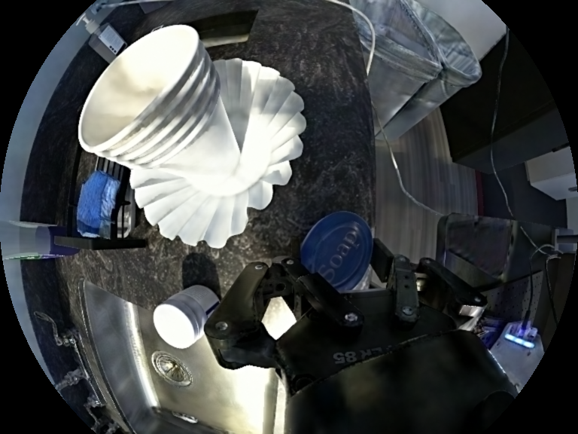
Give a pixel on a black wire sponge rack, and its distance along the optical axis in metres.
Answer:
(83, 245), 0.115 metres

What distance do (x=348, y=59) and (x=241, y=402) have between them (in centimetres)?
70.2

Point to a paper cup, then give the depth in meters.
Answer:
[165, 62], 0.093 meters

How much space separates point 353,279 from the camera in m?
0.144

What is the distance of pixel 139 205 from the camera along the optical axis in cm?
15.1

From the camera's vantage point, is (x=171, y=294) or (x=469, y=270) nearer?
(x=171, y=294)

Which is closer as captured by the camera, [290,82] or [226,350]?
[226,350]

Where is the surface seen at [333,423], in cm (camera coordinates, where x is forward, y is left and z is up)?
(2.5, -0.9, -4.3)

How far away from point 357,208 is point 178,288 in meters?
0.222

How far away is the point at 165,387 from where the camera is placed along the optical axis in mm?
330

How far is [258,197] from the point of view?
0.540 feet

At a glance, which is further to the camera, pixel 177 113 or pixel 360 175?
pixel 360 175

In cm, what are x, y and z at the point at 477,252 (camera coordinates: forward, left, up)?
(24.2, -34.0, -6.3)

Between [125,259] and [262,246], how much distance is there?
7.88 inches

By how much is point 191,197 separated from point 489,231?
489 mm

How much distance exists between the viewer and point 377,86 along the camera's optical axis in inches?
22.49

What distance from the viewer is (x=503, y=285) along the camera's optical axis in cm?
22.0

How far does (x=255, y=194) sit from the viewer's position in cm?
17.4

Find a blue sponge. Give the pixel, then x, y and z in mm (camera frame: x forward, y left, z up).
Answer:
[95, 201], at (135, 196, 16)

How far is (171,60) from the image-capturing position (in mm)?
93
